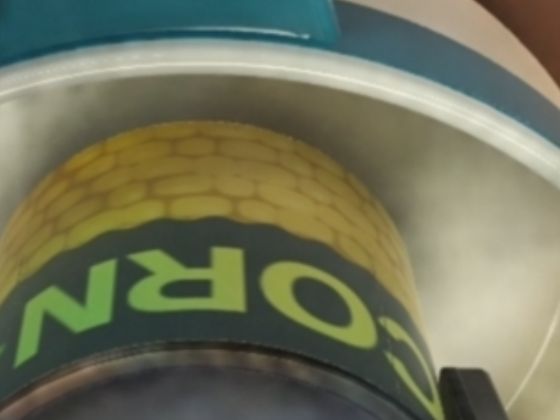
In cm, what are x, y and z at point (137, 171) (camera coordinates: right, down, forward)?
(-1.9, -0.5, 19.2)

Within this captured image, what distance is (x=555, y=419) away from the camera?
0.756ft

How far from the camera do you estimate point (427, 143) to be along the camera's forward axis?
0.215 meters

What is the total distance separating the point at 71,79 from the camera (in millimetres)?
144

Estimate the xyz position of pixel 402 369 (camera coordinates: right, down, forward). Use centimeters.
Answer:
(1.4, 1.8, 17.1)

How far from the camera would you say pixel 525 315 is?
0.754 feet

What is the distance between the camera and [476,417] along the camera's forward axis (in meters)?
0.179

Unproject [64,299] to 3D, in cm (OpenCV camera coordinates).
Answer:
(-2.5, 1.0, 17.1)

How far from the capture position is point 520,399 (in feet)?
0.778

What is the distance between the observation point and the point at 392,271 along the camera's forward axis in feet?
0.635

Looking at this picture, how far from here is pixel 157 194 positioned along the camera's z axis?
0.186 metres

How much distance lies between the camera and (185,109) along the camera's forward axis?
21.0cm
